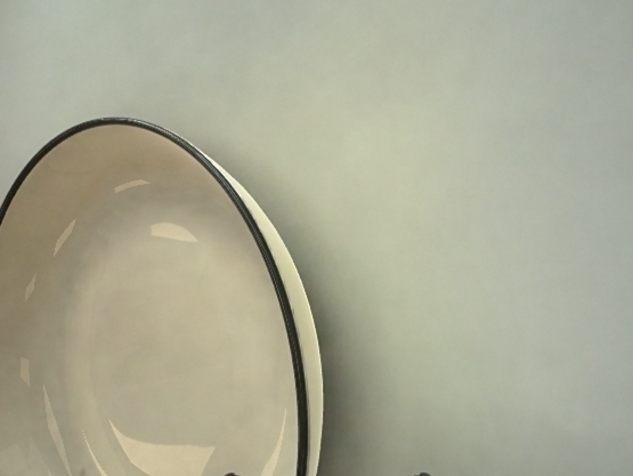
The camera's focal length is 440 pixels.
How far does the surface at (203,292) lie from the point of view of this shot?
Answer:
16.5 cm
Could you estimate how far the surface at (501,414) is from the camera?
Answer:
11.4 cm
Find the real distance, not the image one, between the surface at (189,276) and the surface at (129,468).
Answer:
8.7 cm
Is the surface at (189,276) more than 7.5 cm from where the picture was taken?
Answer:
yep
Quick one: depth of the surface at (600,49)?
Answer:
10.4 cm
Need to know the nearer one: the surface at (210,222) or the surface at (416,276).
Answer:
the surface at (416,276)
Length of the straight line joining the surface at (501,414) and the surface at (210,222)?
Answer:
11.5 cm
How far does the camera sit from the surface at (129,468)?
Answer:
18.5 cm
